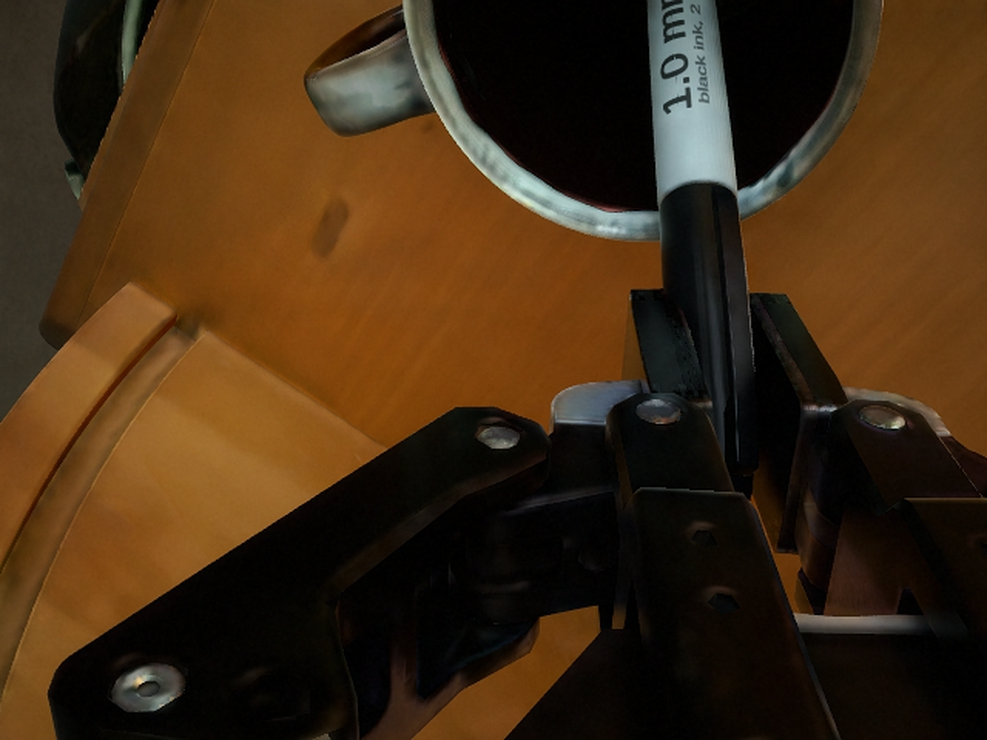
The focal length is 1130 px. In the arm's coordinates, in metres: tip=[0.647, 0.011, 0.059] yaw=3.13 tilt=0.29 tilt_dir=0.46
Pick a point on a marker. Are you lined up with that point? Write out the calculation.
Marker: pixel (676, 85)
Spot straight below the gripper: (758, 100)
Error right in the image ~ -0.010 m
Error up in the image ~ 0.031 m
Image right, in the arm's axes = (cos(yaw), sin(yaw)) = (cos(3.13), sin(3.13)) = (-1.000, 0.012)
Image up, in the arm's axes = (-sin(yaw), cos(yaw)) = (-0.012, -1.000)
Move = error right * image right + error up * image up = -0.010 * (-1.000, 0.012) + 0.031 * (-0.012, -1.000) = (0.010, -0.031) m
Goal = tip + move = (0.647, 0.011) + (0.010, -0.031) = (0.657, -0.020) m
Distance to move = sqrt(0.010**2 + (-0.031)**2) = 0.033 m
Lined up (within 0.02 m)? 0.033 >= 0.02, so no
